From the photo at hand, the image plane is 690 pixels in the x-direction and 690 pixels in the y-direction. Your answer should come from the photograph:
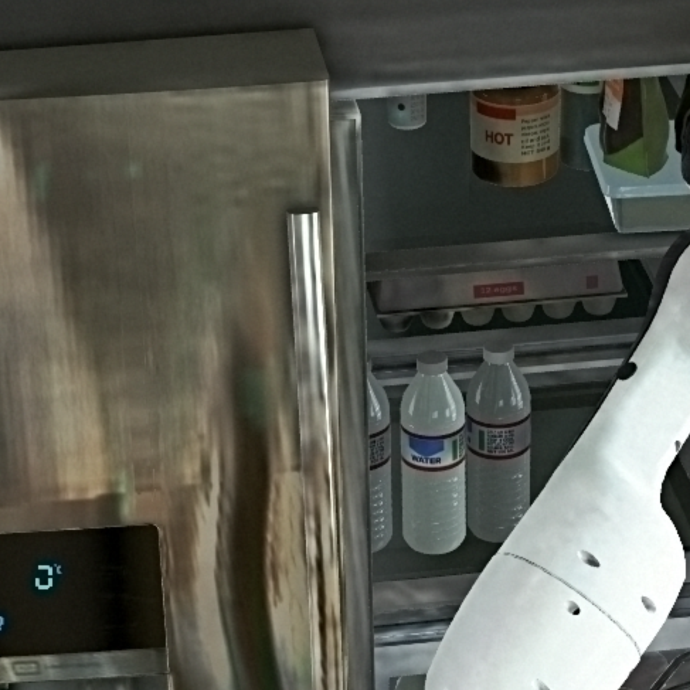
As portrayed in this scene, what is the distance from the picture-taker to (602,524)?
1.655 meters

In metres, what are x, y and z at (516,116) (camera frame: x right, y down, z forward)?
(0.154, -0.205, 2.471)

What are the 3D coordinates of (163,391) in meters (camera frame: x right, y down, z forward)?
(-0.135, 0.035, 2.042)

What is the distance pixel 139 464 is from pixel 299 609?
184 millimetres

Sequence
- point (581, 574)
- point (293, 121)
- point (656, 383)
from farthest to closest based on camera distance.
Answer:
point (293, 121) → point (656, 383) → point (581, 574)

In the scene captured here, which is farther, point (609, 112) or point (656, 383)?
point (609, 112)

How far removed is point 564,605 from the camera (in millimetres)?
1636

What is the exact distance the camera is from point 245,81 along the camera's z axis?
1.941m

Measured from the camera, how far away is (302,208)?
197.9 centimetres

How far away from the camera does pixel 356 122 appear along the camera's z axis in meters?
2.062

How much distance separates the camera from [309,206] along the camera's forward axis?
198.3cm

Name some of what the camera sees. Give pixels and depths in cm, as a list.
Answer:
- water bottle (500, 432): 258.1 cm

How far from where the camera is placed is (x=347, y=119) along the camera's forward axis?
206.0cm

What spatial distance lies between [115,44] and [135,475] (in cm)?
32.4

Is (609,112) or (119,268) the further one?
(609,112)

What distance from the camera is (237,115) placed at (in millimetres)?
1944

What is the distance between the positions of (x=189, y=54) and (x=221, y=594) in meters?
0.428

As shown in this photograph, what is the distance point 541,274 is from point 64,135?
2.712 feet
